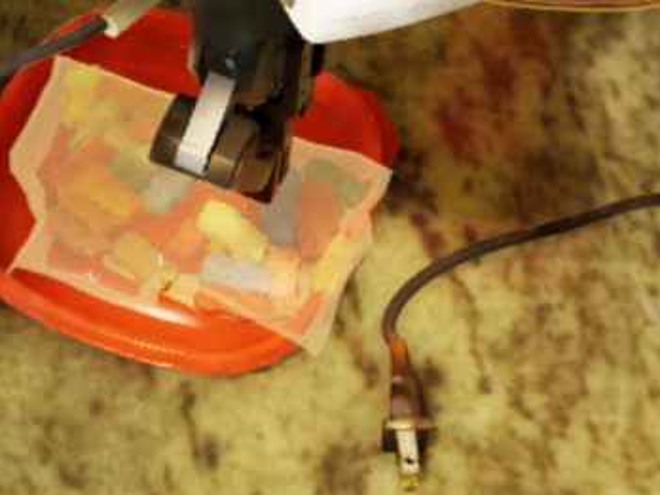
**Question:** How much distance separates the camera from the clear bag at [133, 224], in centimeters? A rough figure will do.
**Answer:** 58

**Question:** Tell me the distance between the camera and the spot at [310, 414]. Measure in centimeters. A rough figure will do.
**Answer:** 58

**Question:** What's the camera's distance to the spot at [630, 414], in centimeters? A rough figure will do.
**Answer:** 59

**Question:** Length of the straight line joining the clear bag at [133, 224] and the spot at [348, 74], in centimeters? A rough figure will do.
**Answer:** 13

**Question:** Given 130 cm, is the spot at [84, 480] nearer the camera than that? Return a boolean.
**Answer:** true

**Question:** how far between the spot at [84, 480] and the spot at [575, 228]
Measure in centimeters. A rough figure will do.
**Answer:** 22

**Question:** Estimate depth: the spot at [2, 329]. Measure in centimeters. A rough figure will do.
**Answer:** 58

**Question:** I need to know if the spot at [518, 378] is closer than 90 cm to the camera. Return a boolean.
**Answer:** true

